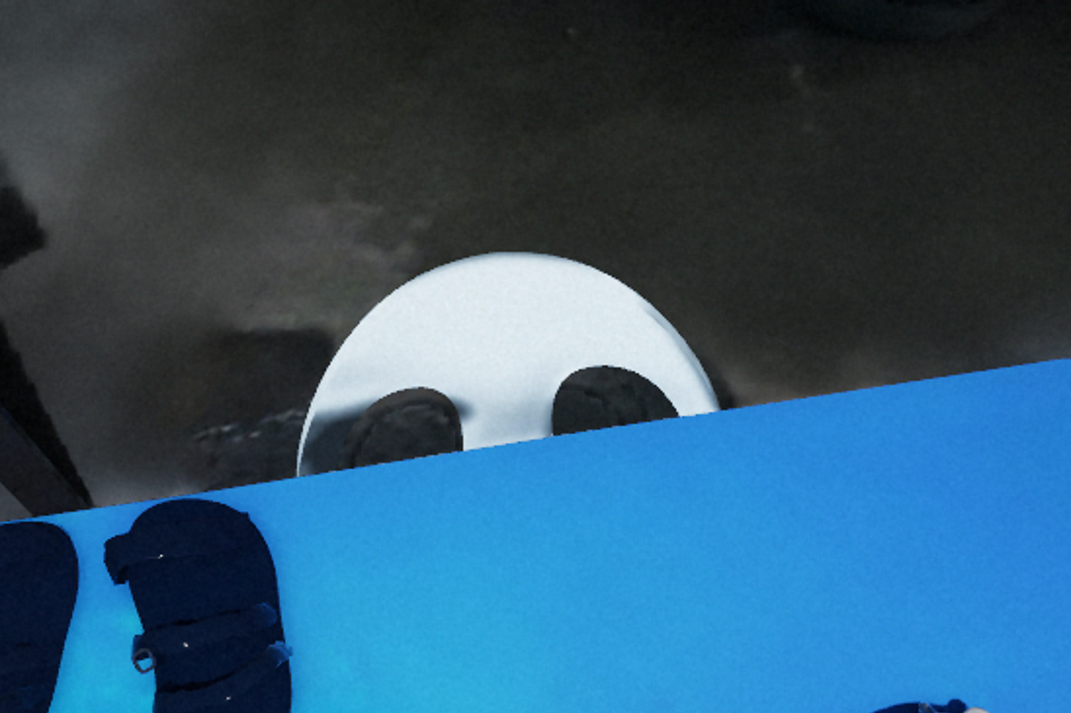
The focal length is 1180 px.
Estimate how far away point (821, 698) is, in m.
0.744
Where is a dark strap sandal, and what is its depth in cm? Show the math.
Location: (212, 655)
Edge pixels: (131, 654), (281, 612)
Size in pixels = √((281 - 131)² + (654 - 612)²) = 156 px
True size ≈ 9.8 cm
Distance = focal length · true size / size in pixels = 1180 · 9.8 / 156 = 74.1 cm
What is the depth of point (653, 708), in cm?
74.4
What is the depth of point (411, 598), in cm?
78.3
